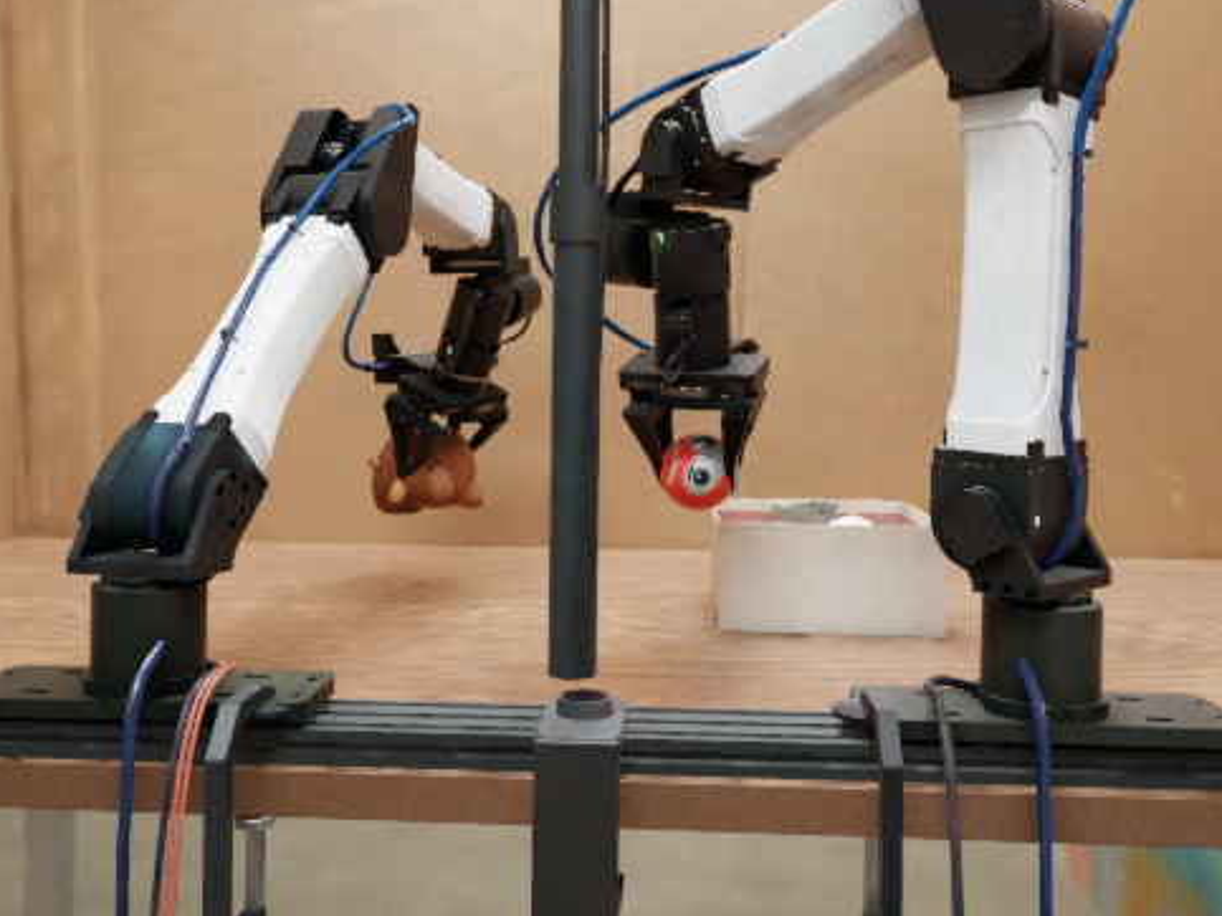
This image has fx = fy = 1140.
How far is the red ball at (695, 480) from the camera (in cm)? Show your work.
Physical span: about 5.7 cm
Opposite edges: (686, 435), (701, 510)
Apparent span = sqrt((701 - 686)^2 + (510 - 435)^2) = 76 px
Depth = focal length * physical span / apparent span = 1140 * 5.7 / 76 = 85.5 cm
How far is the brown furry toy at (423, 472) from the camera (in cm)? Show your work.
Physical span: about 10.7 cm
Opposite edges: (372, 479), (475, 466)
Apparent span = sqrt((475 - 372)^2 + (479 - 466)^2) = 104 px
Depth = focal length * physical span / apparent span = 1140 * 10.7 / 104 = 117.3 cm
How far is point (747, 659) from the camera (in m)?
0.861
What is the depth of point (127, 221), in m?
1.430
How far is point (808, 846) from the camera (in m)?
2.375
